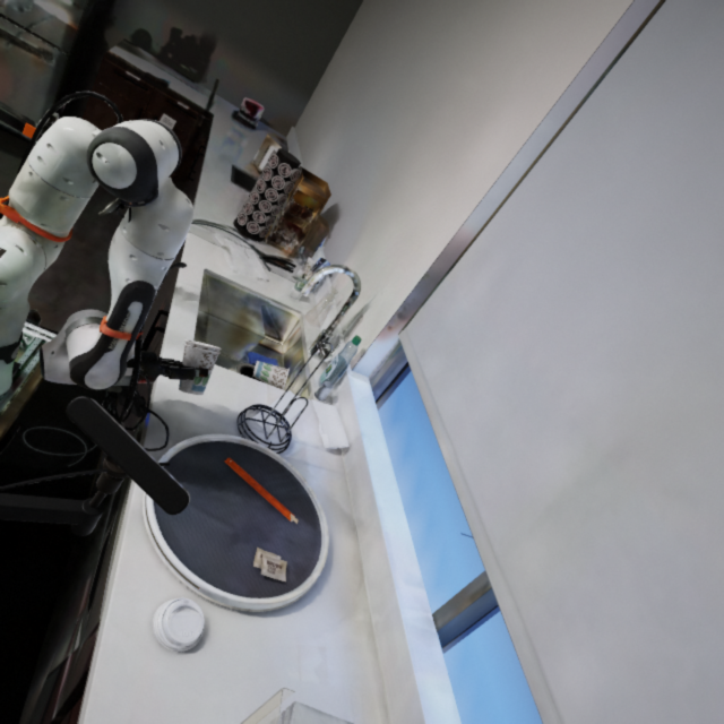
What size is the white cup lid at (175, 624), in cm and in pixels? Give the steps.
True span ≈ 9.1 cm
Opposite edges: (153, 624), (204, 624)
Span in the image = 204 − 153 = 51 px
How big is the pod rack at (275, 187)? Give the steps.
True span ≈ 41.8 cm
Opposite edges: (246, 236), (291, 153)
Span in the image = √((291 − 246)² + (236 − 153)²) = 94 px
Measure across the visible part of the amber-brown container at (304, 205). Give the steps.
True span ≈ 39.1 cm
Opposite edges: (280, 250), (317, 176)
Span in the image = √((317 − 280)² + (250 − 176)²) = 83 px
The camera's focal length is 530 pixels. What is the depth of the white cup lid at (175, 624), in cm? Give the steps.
Distance from the camera = focal length × true span / span in the image = 530 × 9.1 / 51 = 94.6 cm
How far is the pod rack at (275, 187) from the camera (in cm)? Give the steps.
Distance from the camera = focal length × true span / span in the image = 530 × 41.8 / 94 = 235.7 cm
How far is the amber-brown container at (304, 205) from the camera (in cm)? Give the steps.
Distance from the camera = focal length × true span / span in the image = 530 × 39.1 / 83 = 249.7 cm
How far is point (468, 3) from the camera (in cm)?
217.6
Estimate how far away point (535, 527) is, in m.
1.055
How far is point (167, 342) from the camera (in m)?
1.575
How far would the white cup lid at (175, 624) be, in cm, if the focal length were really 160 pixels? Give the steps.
Distance from the camera = focal length × true span / span in the image = 160 × 9.1 / 51 = 28.5 cm
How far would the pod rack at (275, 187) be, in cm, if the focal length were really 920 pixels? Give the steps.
Distance from the camera = focal length × true span / span in the image = 920 × 41.8 / 94 = 409.1 cm
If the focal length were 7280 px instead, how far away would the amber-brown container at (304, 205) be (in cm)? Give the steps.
Distance from the camera = focal length × true span / span in the image = 7280 × 39.1 / 83 = 3429.5 cm
